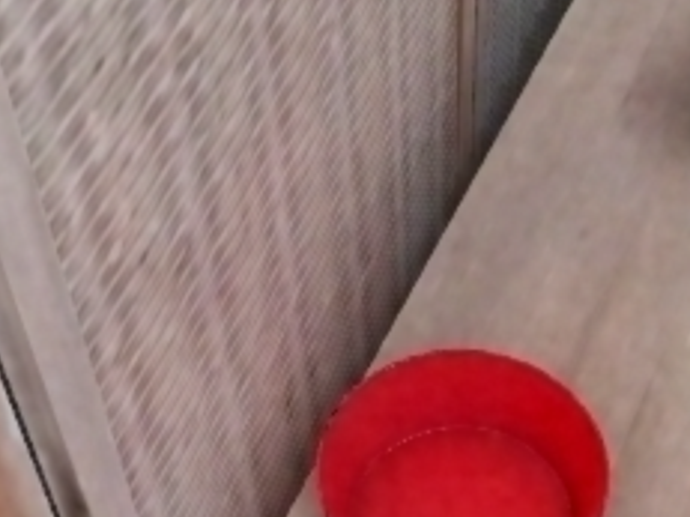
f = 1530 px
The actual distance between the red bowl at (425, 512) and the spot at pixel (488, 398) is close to 5.6 centimeters.
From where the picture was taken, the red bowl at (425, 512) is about 65.0 centimeters away.
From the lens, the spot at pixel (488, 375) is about 65.4 centimeters away.
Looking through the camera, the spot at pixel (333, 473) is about 63.2 centimeters away.
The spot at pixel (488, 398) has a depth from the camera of 66.2 centimeters.
